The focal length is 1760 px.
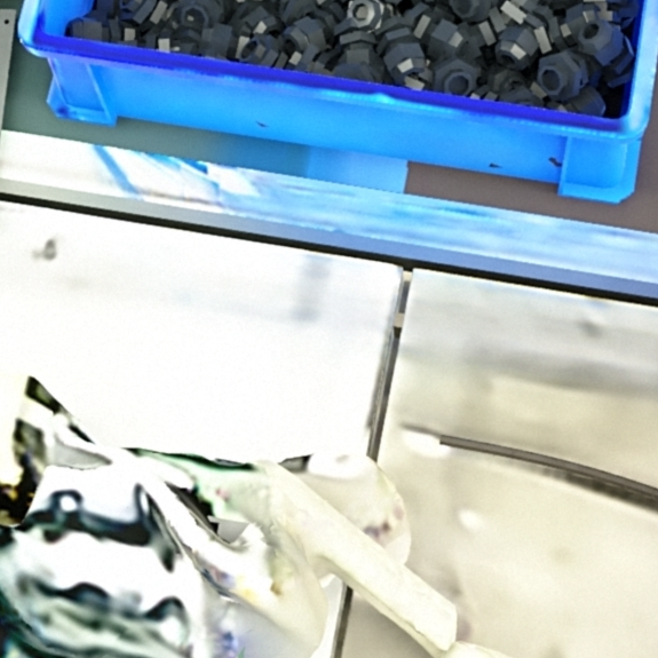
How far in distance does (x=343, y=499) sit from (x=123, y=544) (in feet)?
0.373

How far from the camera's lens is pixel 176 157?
865mm

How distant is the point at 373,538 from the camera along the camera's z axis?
0.780 meters

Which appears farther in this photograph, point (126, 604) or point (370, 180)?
point (370, 180)

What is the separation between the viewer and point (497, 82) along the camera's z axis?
0.827m

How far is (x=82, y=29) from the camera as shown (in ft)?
2.769

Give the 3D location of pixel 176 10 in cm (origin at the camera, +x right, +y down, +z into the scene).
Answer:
(-7.4, -15.5, 85.8)

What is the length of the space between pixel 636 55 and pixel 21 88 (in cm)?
30.5

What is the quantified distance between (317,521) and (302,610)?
4.6 cm

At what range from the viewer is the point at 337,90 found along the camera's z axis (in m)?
0.786

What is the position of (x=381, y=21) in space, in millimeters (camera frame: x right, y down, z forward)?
(25, -146, 830)

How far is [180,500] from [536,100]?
0.864 ft

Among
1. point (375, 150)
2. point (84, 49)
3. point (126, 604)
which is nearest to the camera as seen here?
point (126, 604)

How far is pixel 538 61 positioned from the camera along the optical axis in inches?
33.16

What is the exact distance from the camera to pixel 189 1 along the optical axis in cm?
85.0

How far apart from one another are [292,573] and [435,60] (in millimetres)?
273

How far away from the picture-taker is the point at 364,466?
77.9 cm

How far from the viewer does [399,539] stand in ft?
2.576

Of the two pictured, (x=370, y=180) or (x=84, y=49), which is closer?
(x=84, y=49)

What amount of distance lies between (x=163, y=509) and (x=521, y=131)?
9.70 inches

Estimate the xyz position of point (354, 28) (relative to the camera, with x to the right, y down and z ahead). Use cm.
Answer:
(1.2, -14.2, 83.0)

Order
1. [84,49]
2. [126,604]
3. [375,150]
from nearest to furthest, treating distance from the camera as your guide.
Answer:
[126,604] → [84,49] → [375,150]
